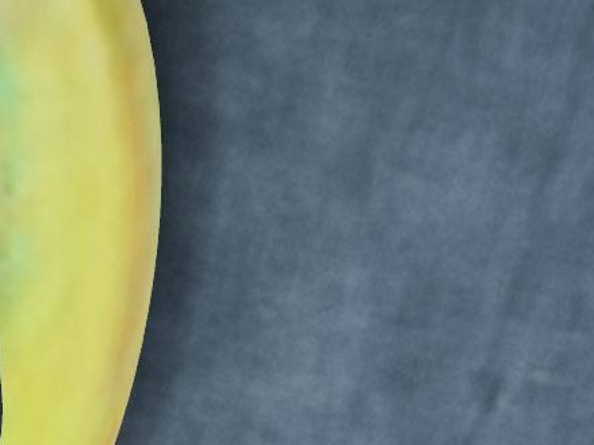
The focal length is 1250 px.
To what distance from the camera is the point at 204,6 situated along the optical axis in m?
0.23

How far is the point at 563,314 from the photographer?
255 mm

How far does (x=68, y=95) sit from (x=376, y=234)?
0.07 m

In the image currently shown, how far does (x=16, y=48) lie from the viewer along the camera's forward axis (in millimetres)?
195

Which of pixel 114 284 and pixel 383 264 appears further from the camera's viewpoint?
pixel 383 264

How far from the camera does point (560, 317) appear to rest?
0.26 meters

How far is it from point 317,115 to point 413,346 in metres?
0.05

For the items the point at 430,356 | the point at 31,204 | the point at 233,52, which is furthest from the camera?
the point at 430,356

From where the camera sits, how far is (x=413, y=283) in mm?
251

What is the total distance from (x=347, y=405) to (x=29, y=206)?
8.9 cm

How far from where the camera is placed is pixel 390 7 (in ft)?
0.75

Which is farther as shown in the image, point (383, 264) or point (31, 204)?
point (383, 264)

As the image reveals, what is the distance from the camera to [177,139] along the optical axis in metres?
0.24

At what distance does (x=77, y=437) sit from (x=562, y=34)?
0.12 m

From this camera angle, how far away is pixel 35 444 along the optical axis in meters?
0.22

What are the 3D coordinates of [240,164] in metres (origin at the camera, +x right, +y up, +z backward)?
(-0.011, 0.011, -0.241)

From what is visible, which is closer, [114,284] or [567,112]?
[114,284]

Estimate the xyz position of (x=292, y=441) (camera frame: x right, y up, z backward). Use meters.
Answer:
(-0.001, -0.047, -0.265)

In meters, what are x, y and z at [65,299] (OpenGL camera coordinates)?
(-0.040, -0.013, -0.213)

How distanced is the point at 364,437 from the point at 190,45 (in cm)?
9.2

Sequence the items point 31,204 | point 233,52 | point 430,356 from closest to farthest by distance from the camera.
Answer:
point 31,204 → point 233,52 → point 430,356

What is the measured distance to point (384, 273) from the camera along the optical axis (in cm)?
25.0

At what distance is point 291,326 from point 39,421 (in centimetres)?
5.7
